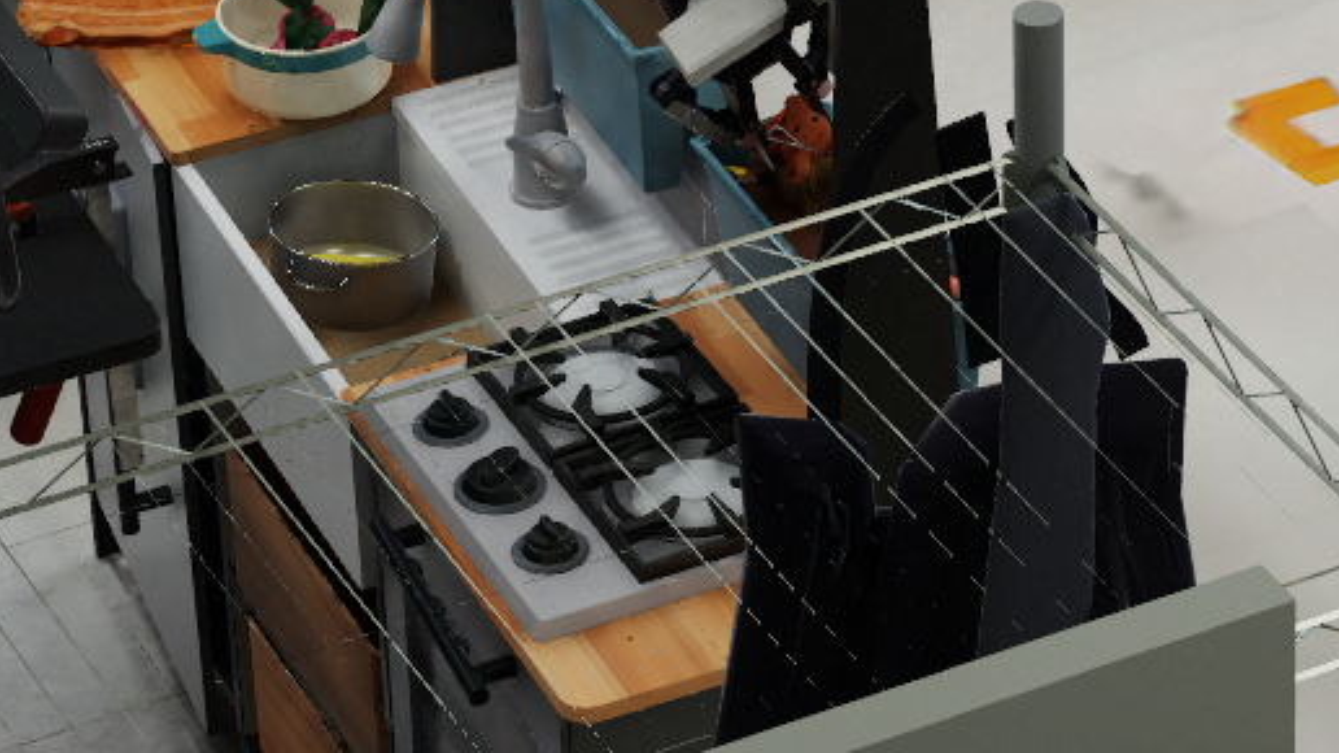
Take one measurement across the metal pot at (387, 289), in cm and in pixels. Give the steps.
Actual span ≈ 11.5 cm
Edge pixels: (269, 255), (435, 255)
Span in the image = 435 - 269 = 166 px
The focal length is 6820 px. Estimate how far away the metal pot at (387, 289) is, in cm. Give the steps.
Depth = focal length * actual span / span in the image = 6820 * 11.5 / 166 = 472.5 cm
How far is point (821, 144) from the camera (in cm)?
433.3
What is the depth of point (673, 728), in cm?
431.7
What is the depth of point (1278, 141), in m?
5.83
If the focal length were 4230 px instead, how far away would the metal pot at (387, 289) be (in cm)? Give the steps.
Depth = focal length * actual span / span in the image = 4230 * 11.5 / 166 = 293.0 cm
